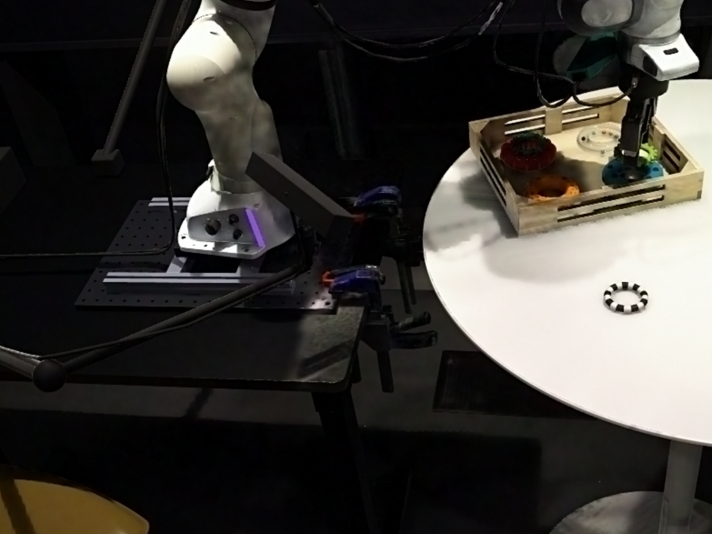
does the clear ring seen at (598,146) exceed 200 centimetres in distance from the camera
no
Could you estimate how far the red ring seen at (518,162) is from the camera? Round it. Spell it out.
one hundred sixty-two centimetres
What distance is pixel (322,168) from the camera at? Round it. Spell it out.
one hundred eighty-eight centimetres
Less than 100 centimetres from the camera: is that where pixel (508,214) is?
no
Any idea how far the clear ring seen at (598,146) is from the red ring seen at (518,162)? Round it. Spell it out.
fourteen centimetres
